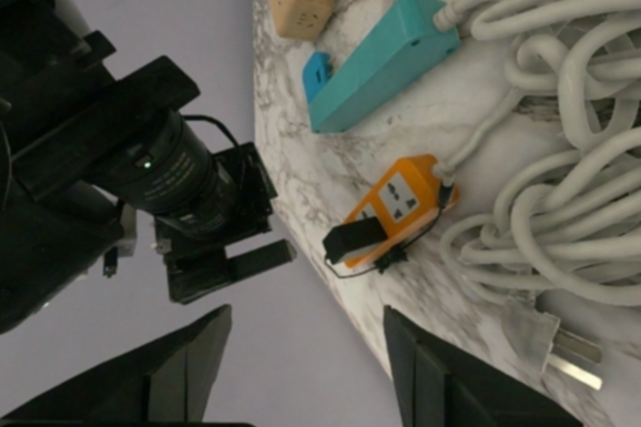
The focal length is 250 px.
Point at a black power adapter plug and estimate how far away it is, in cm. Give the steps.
Pixel: (367, 237)
Edge pixels: (325, 249), (383, 228)
Size in the image = sqrt((383 - 325)**2 + (249 - 228)**2) = 62 px
Actual size ~ 5.8 cm
Depth = focal length * actual size / size in the image = 250 * 5.8 / 62 = 23.4 cm
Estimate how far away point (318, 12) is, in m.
0.287
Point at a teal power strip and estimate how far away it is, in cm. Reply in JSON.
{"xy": [398, 32], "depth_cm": 16.4}
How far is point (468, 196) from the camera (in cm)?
19.1
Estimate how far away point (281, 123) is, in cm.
49.2
